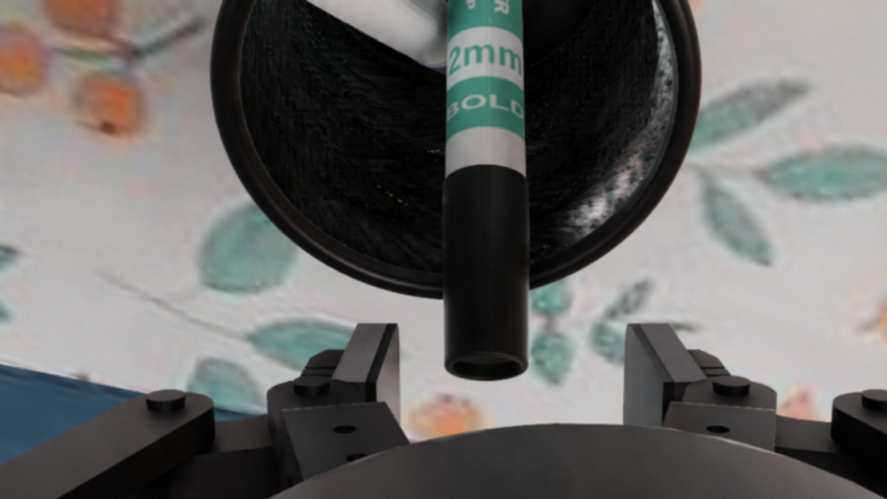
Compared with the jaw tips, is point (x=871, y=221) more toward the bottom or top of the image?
top
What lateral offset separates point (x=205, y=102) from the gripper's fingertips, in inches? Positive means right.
-3
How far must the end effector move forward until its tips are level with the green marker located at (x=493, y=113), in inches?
2
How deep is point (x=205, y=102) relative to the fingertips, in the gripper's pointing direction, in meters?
0.14
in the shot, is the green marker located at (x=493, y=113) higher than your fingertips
yes
